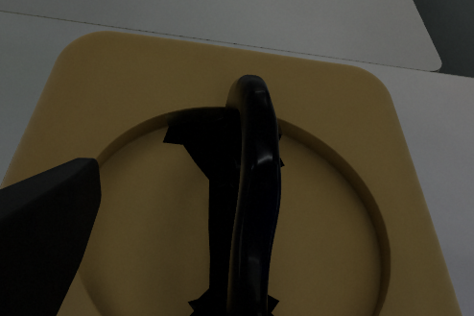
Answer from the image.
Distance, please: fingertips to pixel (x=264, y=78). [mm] 141 mm
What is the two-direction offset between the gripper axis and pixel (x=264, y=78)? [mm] left: 9 mm, then down: 19 mm
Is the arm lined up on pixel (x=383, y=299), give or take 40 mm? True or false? false
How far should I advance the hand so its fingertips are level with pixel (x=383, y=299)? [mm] 50 mm
